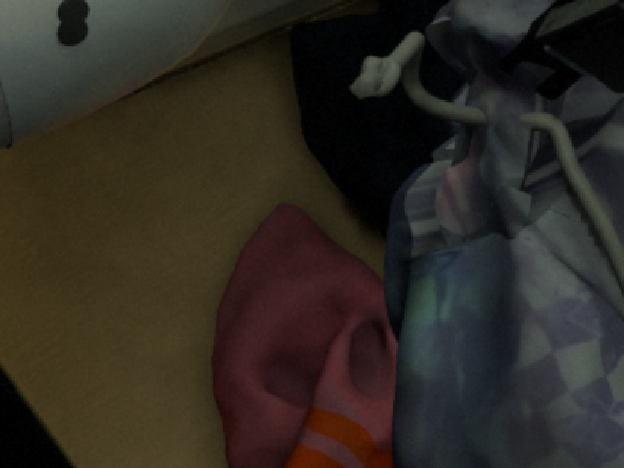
Q: distance the surface at (140, 277) and the white cord at pixel (591, 198)
Give it in centimetres. Use a full sentence.
A: The estimated distance from the white cord at pixel (591, 198) to the surface at (140, 277) is 49 cm.
Q: distance the surface at (387, 360) and the surface at (26, 31)
Give it in centimetres. Use a full sentence.
A: The estimated distance from the surface at (26, 31) to the surface at (387, 360) is 74 cm.
Q: distance the surface at (315, 25) and the surface at (254, 142)
Give it in centimetres. Use a full sentence.
A: The estimated distance from the surface at (254, 142) to the surface at (315, 25) is 6 cm.
Q: As seen in the photo, which lies farther from the camera: the surface at (468, 433) or the surface at (26, 31)? Use a full sentence.
A: From the camera's viewpoint, the farther of the surface at (468, 433) and the surface at (26, 31) is the surface at (468, 433).
Q: Check: the white cord at pixel (591, 198) nearer than 300 cm to camera?
A: Yep.
Q: Between the surface at (254, 142) and the surface at (407, 433), which is nearer the lens? Use a full sentence.
A: Between the surface at (407, 433) and the surface at (254, 142), the one closer to the camera is the surface at (407, 433).
